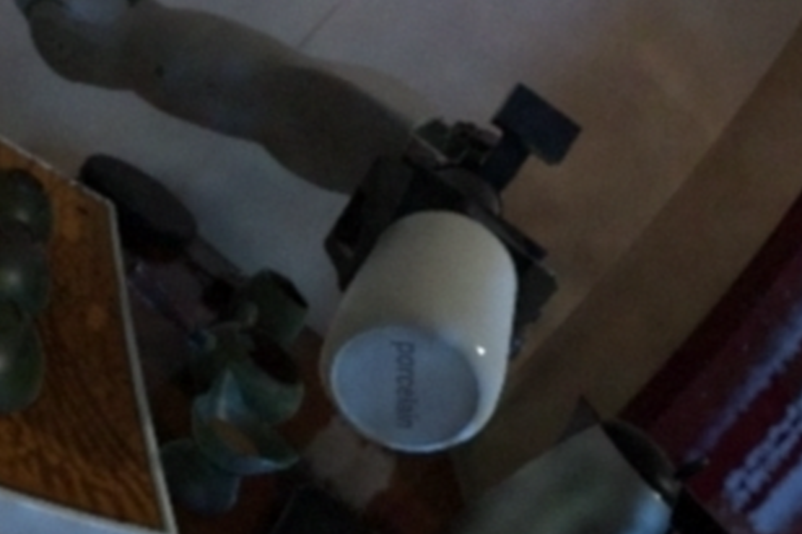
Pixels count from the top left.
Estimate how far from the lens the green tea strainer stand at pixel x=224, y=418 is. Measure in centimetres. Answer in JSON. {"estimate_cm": 36.3}
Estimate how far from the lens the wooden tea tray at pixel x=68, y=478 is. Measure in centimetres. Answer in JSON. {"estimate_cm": 24.4}
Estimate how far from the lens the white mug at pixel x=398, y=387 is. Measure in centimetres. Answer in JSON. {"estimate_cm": 22.5}
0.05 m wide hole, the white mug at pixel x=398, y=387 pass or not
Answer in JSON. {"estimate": false}
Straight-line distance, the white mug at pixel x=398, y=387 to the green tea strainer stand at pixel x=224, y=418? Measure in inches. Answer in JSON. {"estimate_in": 6.7}
